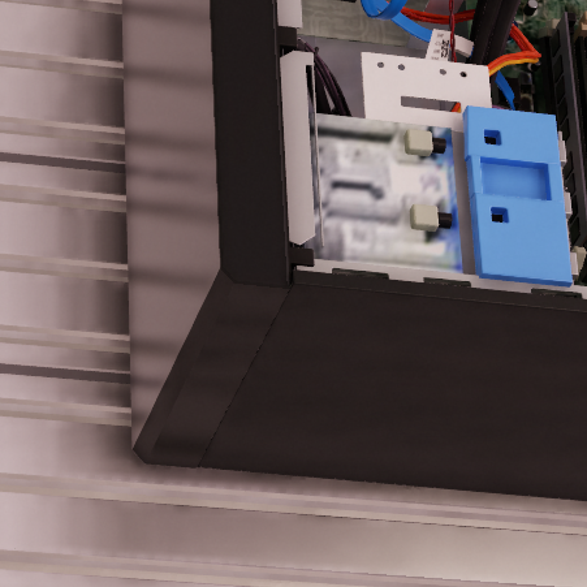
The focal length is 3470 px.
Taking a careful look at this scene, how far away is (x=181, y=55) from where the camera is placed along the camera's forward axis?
162.2cm

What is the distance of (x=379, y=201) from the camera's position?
5.110 feet

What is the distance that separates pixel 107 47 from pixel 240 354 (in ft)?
0.87

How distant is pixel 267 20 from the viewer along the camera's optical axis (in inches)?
62.07

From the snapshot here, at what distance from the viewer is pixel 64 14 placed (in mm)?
1765

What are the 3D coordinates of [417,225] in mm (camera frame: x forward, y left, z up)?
(1552, -55, 30)

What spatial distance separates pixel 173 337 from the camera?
5.184 ft

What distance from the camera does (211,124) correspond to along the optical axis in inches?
60.91

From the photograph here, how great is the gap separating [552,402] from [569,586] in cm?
11.1

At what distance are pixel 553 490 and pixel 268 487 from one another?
0.14 meters

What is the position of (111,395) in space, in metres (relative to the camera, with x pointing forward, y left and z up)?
(1.659, 0.087, -0.049)

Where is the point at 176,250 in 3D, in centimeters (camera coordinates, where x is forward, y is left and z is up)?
(159.2, 5.4, 2.0)

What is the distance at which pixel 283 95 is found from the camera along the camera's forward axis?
1.56 metres

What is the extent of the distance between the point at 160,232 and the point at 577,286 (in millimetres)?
205

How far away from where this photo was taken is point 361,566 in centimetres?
164.8

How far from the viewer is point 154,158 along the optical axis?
166.0cm
